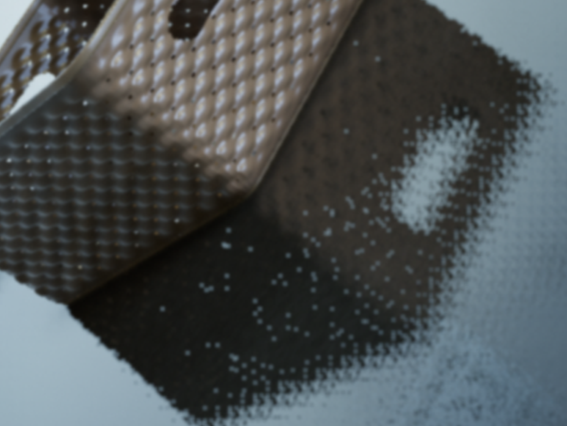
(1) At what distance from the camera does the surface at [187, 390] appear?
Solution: ~34.8 inches.
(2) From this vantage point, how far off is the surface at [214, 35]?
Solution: ~39.6 inches.
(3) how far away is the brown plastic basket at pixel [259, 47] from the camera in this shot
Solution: ~40.1 inches.
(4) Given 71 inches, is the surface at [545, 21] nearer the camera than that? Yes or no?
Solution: Yes.
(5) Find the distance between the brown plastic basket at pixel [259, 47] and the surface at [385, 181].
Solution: ~7.5 inches.
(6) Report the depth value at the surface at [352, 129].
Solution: ~36.7 inches.
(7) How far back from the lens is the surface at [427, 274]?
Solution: ~29.2 inches.
